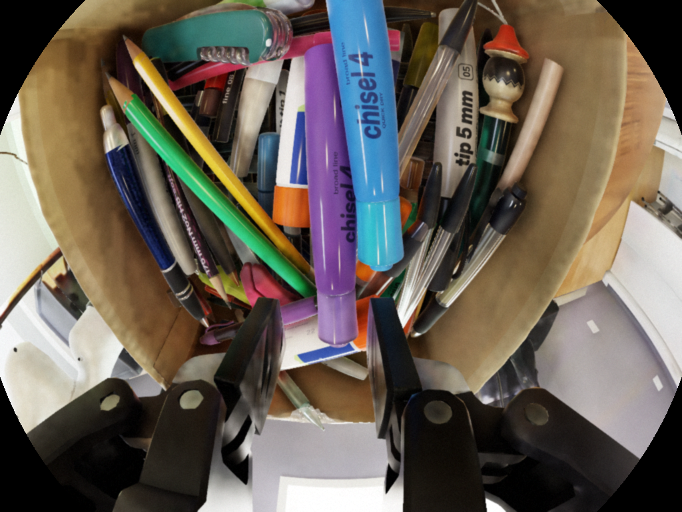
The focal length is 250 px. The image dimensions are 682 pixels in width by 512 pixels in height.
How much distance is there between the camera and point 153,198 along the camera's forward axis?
0.308 ft

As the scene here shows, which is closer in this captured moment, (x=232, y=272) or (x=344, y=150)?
(x=344, y=150)

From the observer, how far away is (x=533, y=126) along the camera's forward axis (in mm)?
62

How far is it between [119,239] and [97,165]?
0.040m

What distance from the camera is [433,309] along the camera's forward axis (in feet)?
0.454

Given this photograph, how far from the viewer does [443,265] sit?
0.370ft

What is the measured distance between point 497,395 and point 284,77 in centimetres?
157.7

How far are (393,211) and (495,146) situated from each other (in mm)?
56

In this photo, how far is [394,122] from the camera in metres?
0.067

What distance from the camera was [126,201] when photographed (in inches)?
3.26

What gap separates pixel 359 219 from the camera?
3.28 inches

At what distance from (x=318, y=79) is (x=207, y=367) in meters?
0.090

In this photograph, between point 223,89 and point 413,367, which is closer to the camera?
point 413,367

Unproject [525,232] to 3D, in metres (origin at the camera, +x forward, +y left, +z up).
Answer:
(0.083, -0.076, 0.010)

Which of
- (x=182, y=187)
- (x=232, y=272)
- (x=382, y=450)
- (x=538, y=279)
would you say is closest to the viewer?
(x=538, y=279)

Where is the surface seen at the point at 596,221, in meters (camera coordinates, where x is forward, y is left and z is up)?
(0.162, -0.270, 0.037)

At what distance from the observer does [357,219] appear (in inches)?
3.33

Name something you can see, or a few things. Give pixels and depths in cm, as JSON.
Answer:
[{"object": "teal pocket knife", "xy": [194, 37], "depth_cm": 5.7}, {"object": "green pencil", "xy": [252, 235], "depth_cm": 10.5}, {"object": "clear pen", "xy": [459, 30], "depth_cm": 5.1}, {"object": "blue marker", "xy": [363, 55], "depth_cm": 5.4}, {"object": "ballpoint", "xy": [126, 164], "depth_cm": 7.6}]
